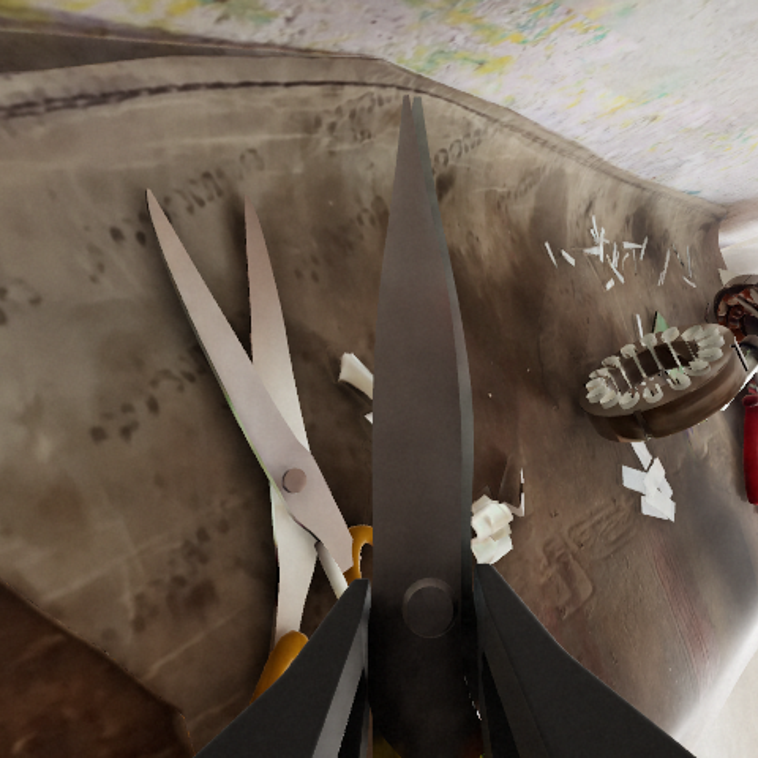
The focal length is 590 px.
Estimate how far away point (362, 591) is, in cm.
10.0
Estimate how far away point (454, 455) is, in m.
0.106
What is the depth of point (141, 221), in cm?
20.6
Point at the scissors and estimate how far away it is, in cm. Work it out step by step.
Position in the image: (409, 706)
Edge pixels: (372, 428), (473, 425)
Size in pixels = √((473 − 372)² + (428 − 425)²) = 101 px
Physical size ≈ 1.8 cm
Distance from the camera = focal length × physical size / size in pixels = 590 × 1.8 / 101 = 10.5 cm
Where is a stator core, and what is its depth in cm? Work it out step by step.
Position in the image: (695, 394)
Edge pixels: (589, 421), (738, 346)
Size in pixels = √((738 − 589)² + (421 − 346)²) = 167 px
Physical size ≈ 9.1 cm
Distance from the camera = focal length × physical size / size in pixels = 590 × 9.1 / 167 = 32.1 cm
